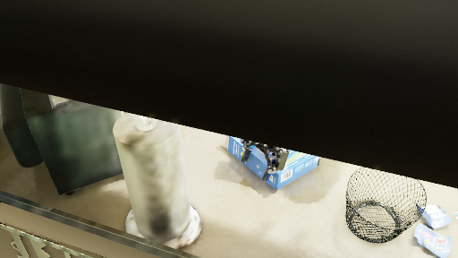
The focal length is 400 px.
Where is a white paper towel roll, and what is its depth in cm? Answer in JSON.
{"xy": [144, 158], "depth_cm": 75.3}
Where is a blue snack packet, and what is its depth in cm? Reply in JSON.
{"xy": [430, 238], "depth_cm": 91.9}
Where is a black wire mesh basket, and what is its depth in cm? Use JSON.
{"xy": [401, 228], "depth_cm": 83.2}
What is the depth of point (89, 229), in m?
0.811
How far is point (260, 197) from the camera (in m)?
1.045
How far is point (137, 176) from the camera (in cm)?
78.8
